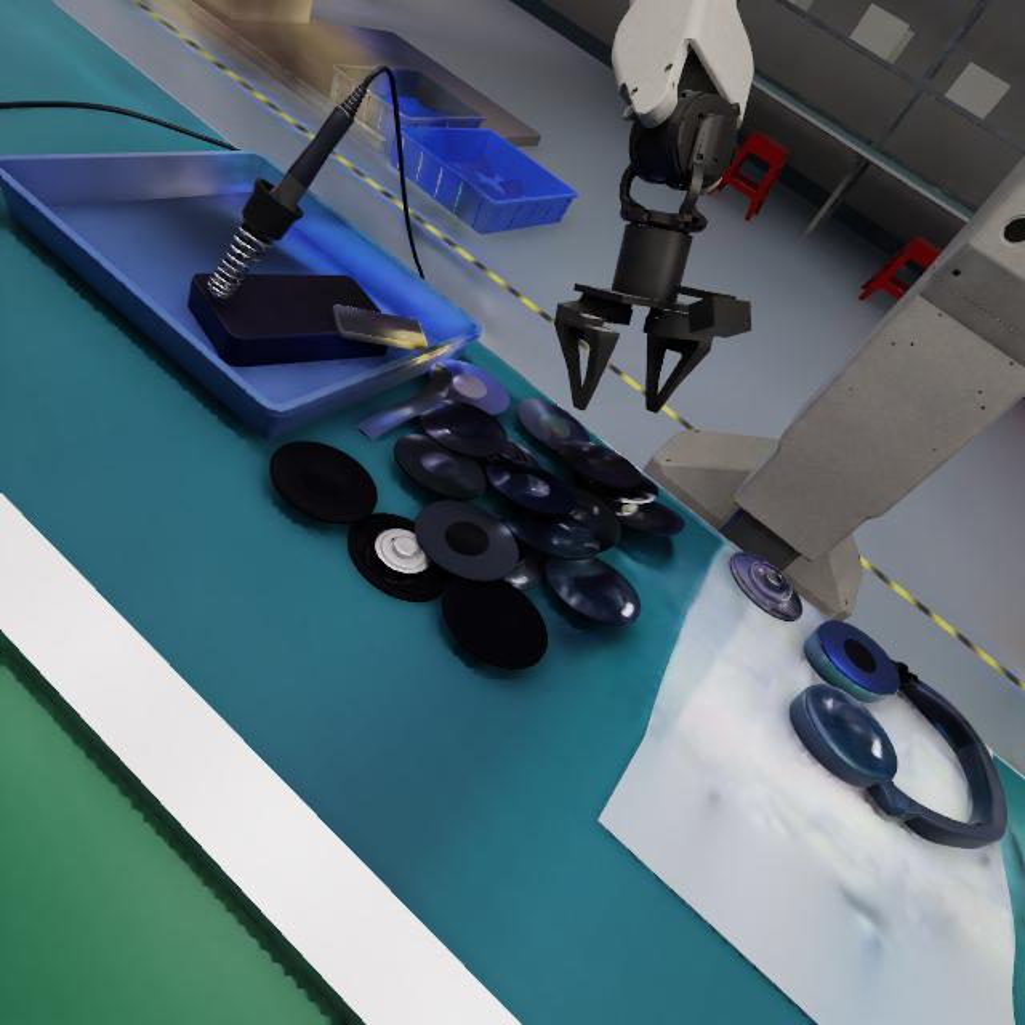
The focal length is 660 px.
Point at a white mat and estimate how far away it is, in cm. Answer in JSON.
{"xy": [804, 881], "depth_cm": 42.6}
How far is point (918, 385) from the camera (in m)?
0.87
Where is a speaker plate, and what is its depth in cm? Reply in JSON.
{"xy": [550, 422], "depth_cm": 63.9}
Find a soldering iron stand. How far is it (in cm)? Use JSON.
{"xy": [241, 311], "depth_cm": 52.9}
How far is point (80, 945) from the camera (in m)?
0.27
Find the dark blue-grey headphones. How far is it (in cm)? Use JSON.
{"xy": [856, 748], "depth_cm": 49.3}
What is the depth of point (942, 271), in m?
0.79
